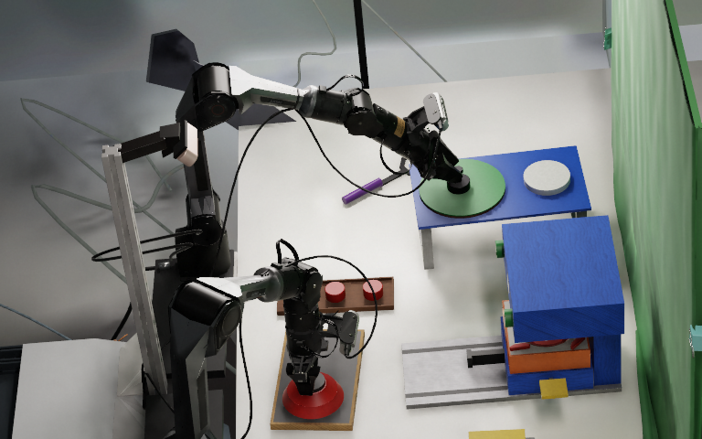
distance from camera to the red bowl at <323, 404>: 3.73 meters
the blue table at <526, 191> z distance from camera: 3.98 meters
measured depth of the machine at <564, 259>: 3.66 meters
sensor-to-spot at pixel <29, 380> distance: 3.90 meters
the green cloth at <641, 375> depth value: 3.77 meters
